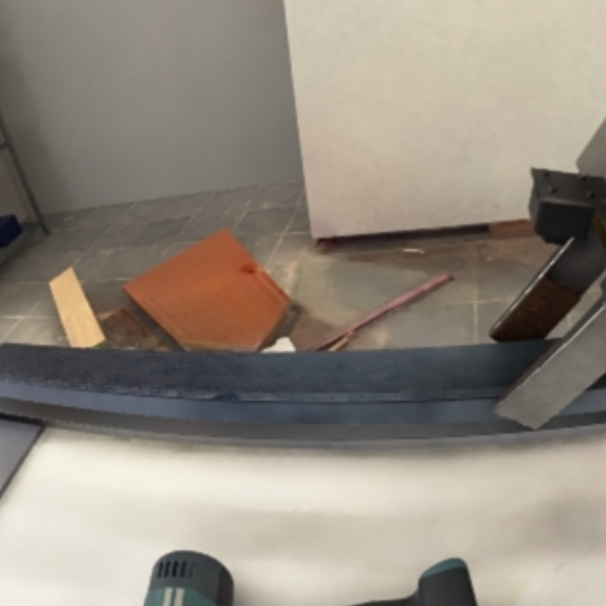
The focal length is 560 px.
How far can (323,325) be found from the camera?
2.00m

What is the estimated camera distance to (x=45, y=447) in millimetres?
545

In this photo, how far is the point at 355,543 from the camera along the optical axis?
15.17 inches

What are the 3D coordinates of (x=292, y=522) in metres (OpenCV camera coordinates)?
(-0.011, 0.171, 0.415)

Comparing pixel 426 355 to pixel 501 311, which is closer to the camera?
pixel 426 355

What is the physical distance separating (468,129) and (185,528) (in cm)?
196.3

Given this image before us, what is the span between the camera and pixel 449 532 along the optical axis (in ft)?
1.22

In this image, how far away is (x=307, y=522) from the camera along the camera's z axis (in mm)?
411

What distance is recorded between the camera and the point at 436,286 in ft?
6.58

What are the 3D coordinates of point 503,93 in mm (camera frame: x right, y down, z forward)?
(765, -793, 1938)

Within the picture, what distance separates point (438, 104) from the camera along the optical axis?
6.667 ft

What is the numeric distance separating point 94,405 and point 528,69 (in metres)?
2.05

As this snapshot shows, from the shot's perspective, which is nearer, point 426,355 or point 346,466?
point 426,355

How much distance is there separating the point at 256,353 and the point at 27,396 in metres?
0.17

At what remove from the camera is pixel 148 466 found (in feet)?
1.63

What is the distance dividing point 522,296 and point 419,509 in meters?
0.20

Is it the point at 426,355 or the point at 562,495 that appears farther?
the point at 562,495
